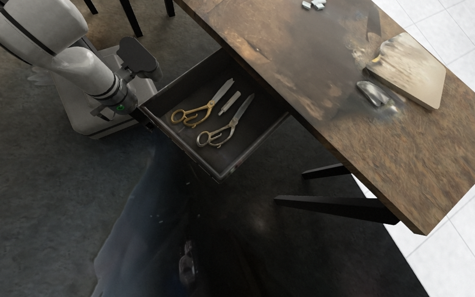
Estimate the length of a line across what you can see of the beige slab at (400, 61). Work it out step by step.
Actual size ≈ 25.5 cm
Opposite edges: (378, 48), (442, 86)
Size in the image = sqrt((442 - 378)^2 + (86 - 48)^2) = 74 px
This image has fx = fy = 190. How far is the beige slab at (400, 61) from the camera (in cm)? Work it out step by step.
Depth = focal length * actual size / size in the image = 190 * 25.5 / 74 = 65.5 cm
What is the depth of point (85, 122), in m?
1.172
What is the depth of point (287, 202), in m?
1.299
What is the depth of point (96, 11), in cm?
166.7
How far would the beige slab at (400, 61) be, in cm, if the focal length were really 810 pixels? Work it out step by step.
Depth = focal length * actual size / size in the image = 810 * 25.5 / 74 = 279.1 cm
